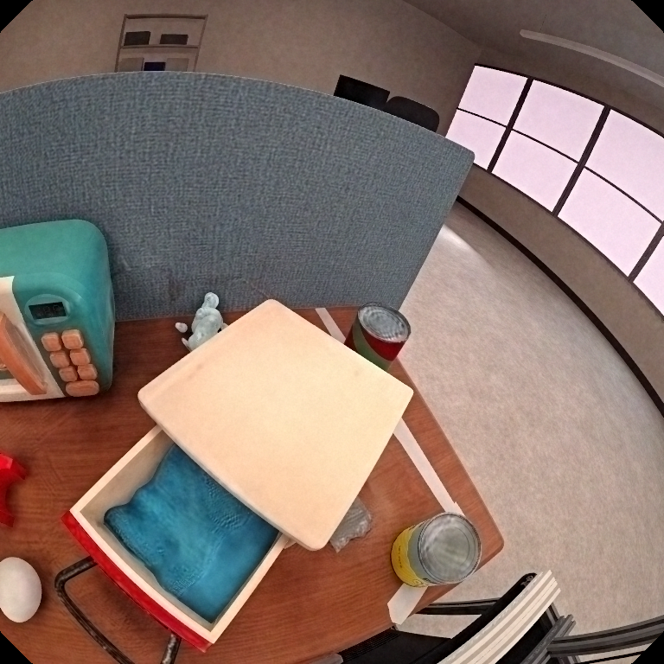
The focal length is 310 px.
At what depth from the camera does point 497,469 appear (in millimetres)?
1088

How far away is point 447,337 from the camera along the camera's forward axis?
1650 mm

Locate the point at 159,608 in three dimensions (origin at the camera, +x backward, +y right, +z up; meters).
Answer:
(-0.097, -0.091, -0.146)

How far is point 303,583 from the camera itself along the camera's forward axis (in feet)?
0.628

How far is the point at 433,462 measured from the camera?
0.309 metres

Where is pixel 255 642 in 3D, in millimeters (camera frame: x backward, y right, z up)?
(-143, -58, -236)

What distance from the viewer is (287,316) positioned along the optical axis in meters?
0.262

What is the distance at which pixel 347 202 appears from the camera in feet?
1.113

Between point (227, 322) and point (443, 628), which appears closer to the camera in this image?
point (227, 322)

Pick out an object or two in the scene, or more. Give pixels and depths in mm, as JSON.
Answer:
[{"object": "wooden drawer box", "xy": [309, 411], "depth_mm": 201}, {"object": "can", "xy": [431, 546], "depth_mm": 193}]

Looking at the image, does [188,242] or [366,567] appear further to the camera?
[188,242]

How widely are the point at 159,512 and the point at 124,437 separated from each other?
10.3 centimetres

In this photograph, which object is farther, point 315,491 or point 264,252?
point 264,252

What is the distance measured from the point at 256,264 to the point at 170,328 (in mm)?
131

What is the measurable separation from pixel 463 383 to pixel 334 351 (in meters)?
1.359

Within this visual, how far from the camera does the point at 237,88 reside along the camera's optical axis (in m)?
0.203

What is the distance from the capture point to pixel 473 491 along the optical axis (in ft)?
0.957

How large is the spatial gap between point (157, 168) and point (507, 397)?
1705 mm
